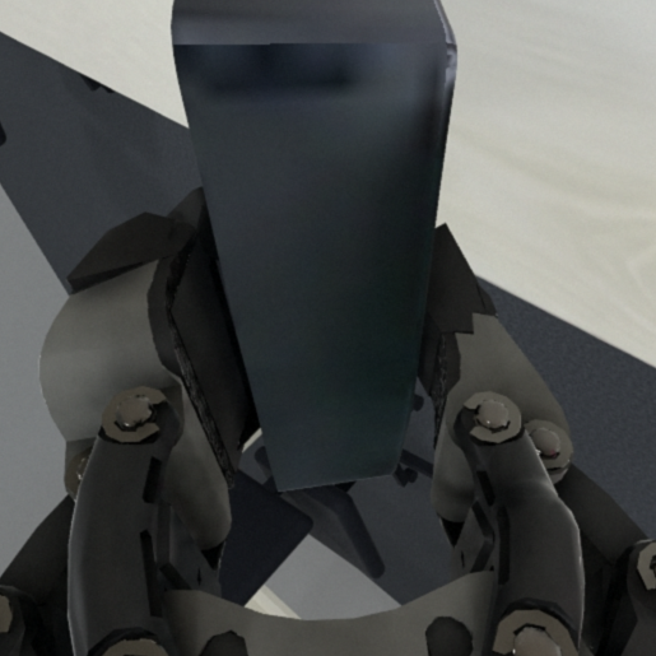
1. What's the distance from my viewpoint to the point at (293, 441) (mm)? Just the number.
133
2. Order the point at (324, 178) and the point at (301, 399) by distance to the camera: which is closest?
point at (324, 178)
3. Need depth of the black tray at (293, 154) from the camera. [mm] Just the number.
75
4. Tell me the distance from the camera to the point at (345, 636). [mm] Just the number.
65
5. Is the distance from the camera to the point at (45, 372) smaller than the distance from the camera to the point at (358, 428)? True or false?
true
6. Depth reading at the point at (302, 172) (mm)? Just the number.
78
